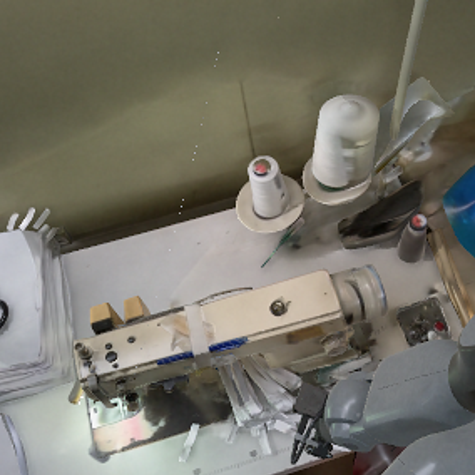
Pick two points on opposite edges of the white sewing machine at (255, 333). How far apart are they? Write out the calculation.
Real size: about 44.9 cm
Endpoints: (82, 386), (362, 302)
Apparent size = sqrt((362 - 82)^2 + (386 - 302)^2) = 292 px
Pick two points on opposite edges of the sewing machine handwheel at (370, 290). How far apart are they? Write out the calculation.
Real size: about 8.8 cm
Endpoints: (364, 266), (377, 317)
Apparent size = sqrt((377 - 364)^2 + (317 - 266)^2) = 53 px
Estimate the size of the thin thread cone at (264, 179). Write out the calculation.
Real size: about 11.7 cm
Endpoints: (257, 157), (276, 215)
Apparent size = sqrt((276 - 257)^2 + (215 - 157)^2) = 61 px
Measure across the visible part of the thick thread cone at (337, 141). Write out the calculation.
Real size: about 10.3 cm
Endpoints: (316, 138), (374, 147)
Apparent size = sqrt((374 - 316)^2 + (147 - 138)^2) = 59 px
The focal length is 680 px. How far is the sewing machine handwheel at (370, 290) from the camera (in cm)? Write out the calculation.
Depth = focal length * real size / apparent size = 680 * 8.8 / 53 = 112.9 cm
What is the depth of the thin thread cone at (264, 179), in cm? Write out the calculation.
Depth = focal length * real size / apparent size = 680 * 11.7 / 61 = 130.4 cm
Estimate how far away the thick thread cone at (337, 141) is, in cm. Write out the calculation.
Depth = focal length * real size / apparent size = 680 * 10.3 / 59 = 118.7 cm
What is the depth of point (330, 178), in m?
1.25
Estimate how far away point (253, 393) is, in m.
1.20
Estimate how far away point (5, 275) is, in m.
1.29
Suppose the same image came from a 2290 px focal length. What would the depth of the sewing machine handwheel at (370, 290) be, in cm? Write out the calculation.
Depth = focal length * real size / apparent size = 2290 * 8.8 / 53 = 380.2 cm
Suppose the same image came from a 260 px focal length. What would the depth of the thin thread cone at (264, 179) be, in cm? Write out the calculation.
Depth = focal length * real size / apparent size = 260 * 11.7 / 61 = 49.9 cm
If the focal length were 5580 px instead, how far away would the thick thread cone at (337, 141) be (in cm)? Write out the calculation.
Depth = focal length * real size / apparent size = 5580 * 10.3 / 59 = 974.1 cm
